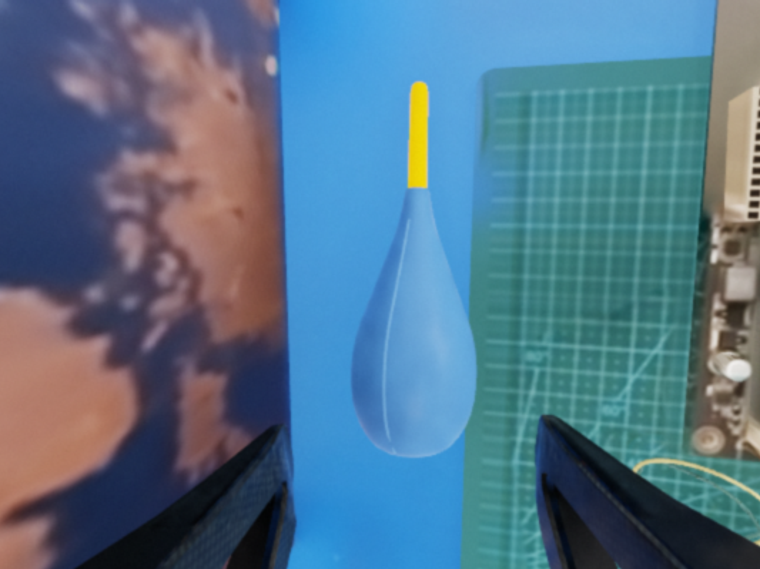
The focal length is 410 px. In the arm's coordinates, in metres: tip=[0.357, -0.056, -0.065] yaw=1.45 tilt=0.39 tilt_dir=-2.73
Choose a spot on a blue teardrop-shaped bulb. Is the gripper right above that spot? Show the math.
Blue teardrop-shaped bulb: at (401, 375)
Where the gripper would land: (432, 392)
Error right in the image ~ -0.010 m
Error up in the image ~ 0.005 m
Image right, in the arm's axes = (cos(yaw), sin(yaw)) = (cos(1.45), sin(1.45)) = (0.121, 0.993)
Image up, in the arm's axes = (-sin(yaw), cos(yaw)) = (-0.993, 0.121)
Move = error right * image right + error up * image up = -0.010 * (0.121, 0.993) + 0.005 * (-0.993, 0.121) = (-0.006, -0.009) m
New position = tip + move = (0.357, -0.056) + (-0.006, -0.009) = (0.351, -0.065) m
Length of the move = sqrt((-0.006)**2 + (-0.009)**2) = 0.011 m
Lined up (within 0.02 m)? 0.011 < 0.02, so yes
